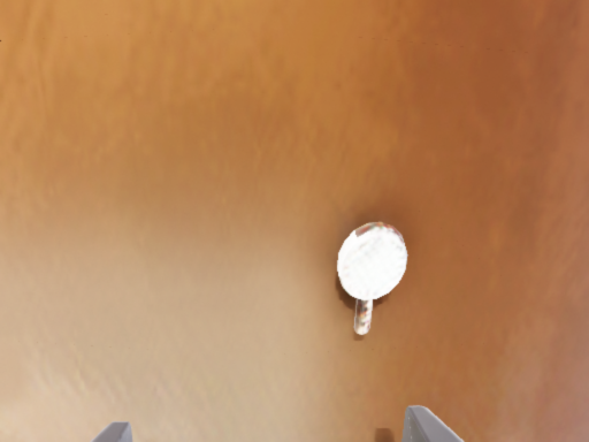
Q1. Along the tool's pointing axis, how far past the tip is pixel (x=400, y=274) (cm)?
A1. 1.6 centimetres

Q2. Is pixel (x=367, y=228) sitting left or right of the fingertips?
A2. Right

Q3. Which side of the fingers is pixel (x=400, y=274) on, and how far over (cm)?
A3. 2.2 centimetres to the right

Q4. Pixel (x=367, y=228) is how far from the camera (cm)?
A4. 11.6 centimetres

Q5. What's the spacing between the jaw tips and pixel (x=391, y=276) (cm)?
A5. 3.4 centimetres

